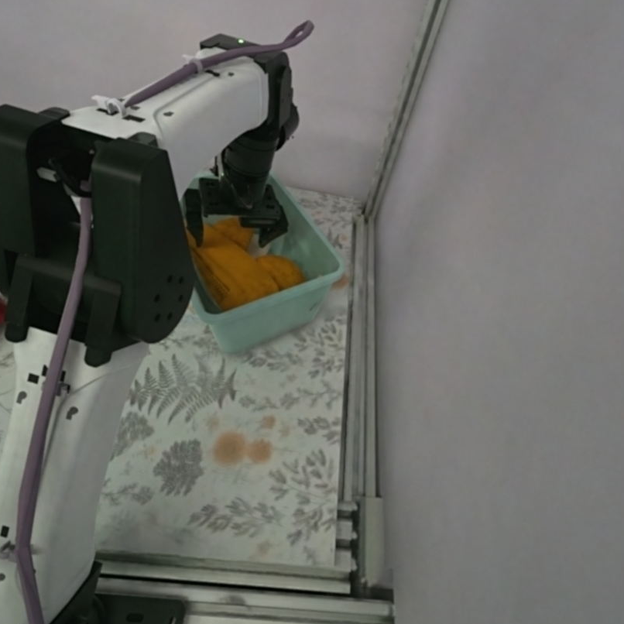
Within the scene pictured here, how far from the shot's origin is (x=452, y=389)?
0.311 meters

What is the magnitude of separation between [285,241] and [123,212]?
1.443 ft

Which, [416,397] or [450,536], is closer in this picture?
[450,536]

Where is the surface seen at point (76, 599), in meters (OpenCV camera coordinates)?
(-0.168, 0.205, 0.273)

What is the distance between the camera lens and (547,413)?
19.1cm

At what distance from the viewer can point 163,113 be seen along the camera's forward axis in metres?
0.202

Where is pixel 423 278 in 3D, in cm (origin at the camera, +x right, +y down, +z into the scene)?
(15.1, -4.7, 42.3)

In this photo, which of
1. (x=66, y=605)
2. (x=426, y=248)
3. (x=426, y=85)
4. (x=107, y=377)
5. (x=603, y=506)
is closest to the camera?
(x=603, y=506)

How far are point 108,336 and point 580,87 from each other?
1.082 feet

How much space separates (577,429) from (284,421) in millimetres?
375

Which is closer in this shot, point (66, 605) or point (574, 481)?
point (574, 481)

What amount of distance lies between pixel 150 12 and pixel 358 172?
0.484 m

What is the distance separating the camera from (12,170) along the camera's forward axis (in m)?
0.173

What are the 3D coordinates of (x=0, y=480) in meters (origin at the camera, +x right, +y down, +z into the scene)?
(-0.190, 0.101, 0.229)

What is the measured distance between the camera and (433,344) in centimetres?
36.6

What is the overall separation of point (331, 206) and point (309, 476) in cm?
56.8

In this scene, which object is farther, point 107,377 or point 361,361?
point 361,361

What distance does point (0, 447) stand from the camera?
44.1 cm

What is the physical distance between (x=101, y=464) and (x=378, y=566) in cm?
36.0

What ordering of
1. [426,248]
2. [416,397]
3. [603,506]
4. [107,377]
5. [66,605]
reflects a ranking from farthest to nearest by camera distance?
[426,248], [416,397], [66,605], [107,377], [603,506]

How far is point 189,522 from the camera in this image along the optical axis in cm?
41.7

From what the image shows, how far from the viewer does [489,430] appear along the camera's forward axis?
0.808ft

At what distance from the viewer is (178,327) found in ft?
1.810
